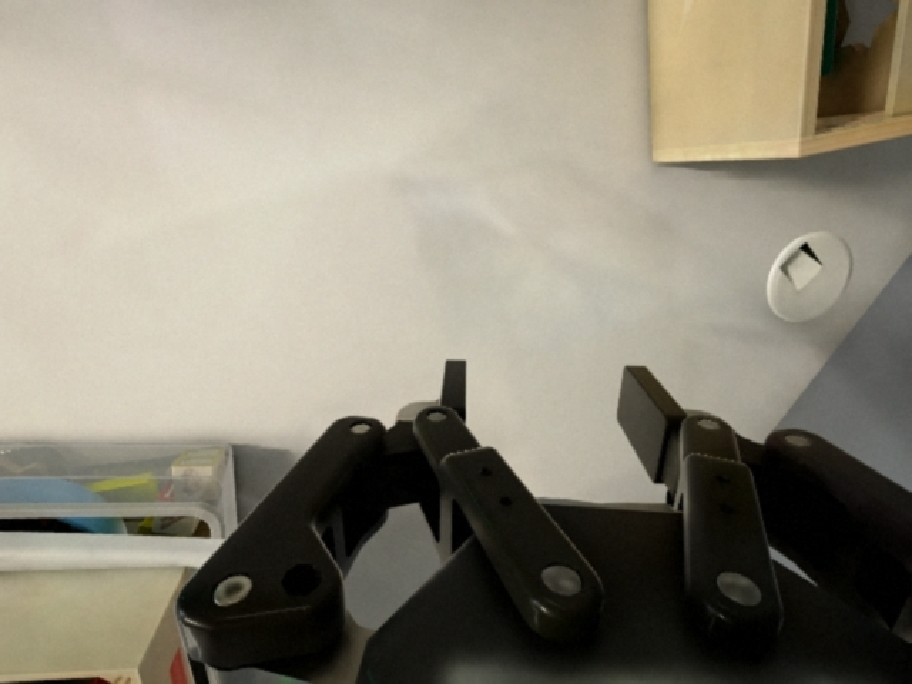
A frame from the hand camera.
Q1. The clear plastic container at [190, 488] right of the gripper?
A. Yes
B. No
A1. B. No

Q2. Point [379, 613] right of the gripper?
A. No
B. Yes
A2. A. No

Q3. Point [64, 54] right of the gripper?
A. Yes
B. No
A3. B. No

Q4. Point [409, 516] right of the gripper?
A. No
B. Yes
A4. A. No

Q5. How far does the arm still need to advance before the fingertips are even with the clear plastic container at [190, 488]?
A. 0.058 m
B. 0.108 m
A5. B. 0.108 m

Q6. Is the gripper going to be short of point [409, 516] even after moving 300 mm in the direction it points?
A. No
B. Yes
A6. A. No

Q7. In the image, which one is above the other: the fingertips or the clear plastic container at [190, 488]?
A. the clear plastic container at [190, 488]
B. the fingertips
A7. B. the fingertips

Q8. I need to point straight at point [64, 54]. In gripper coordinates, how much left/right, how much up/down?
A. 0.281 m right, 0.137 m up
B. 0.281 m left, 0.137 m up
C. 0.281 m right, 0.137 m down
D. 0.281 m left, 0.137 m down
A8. B. 0.281 m left, 0.137 m up

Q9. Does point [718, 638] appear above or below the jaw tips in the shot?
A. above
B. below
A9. B. below

